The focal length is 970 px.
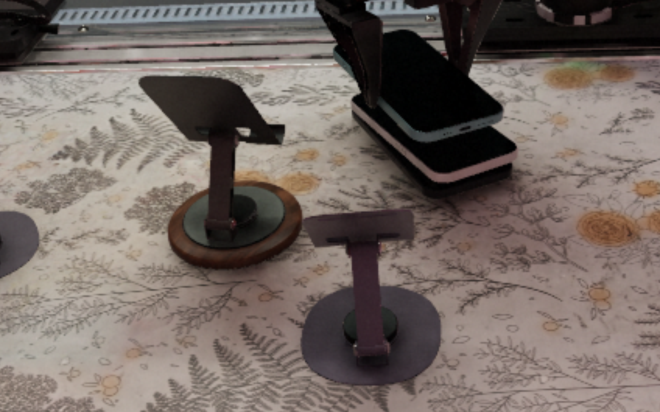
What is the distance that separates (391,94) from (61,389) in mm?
294

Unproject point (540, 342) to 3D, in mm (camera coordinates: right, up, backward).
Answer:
(123, -79, -566)

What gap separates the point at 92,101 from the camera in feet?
2.776

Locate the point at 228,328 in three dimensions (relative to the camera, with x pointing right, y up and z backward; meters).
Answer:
(-0.063, -0.075, -0.600)

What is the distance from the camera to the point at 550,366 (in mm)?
551

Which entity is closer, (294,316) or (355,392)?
(355,392)

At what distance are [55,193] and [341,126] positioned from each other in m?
0.229

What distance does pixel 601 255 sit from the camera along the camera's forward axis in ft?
2.042

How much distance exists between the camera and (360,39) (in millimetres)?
632

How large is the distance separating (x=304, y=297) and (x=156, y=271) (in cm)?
10.7

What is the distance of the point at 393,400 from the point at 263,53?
0.435m

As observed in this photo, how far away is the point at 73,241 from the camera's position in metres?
0.685

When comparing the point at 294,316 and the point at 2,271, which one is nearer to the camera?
the point at 294,316

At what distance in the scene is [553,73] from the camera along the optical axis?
0.813m

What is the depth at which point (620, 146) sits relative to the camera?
71.8cm

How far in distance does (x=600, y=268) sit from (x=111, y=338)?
30.9 cm

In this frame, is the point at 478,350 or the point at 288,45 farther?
the point at 288,45

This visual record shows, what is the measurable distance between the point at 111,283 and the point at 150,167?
0.448ft

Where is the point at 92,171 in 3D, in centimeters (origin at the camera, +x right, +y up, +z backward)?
(-18.6, 2.7, -75.6)

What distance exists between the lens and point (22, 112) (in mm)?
841

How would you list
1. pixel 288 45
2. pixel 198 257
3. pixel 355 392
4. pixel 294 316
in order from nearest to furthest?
1. pixel 355 392
2. pixel 294 316
3. pixel 198 257
4. pixel 288 45

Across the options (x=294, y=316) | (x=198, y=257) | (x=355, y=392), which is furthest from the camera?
(x=198, y=257)

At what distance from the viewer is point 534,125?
0.752 meters
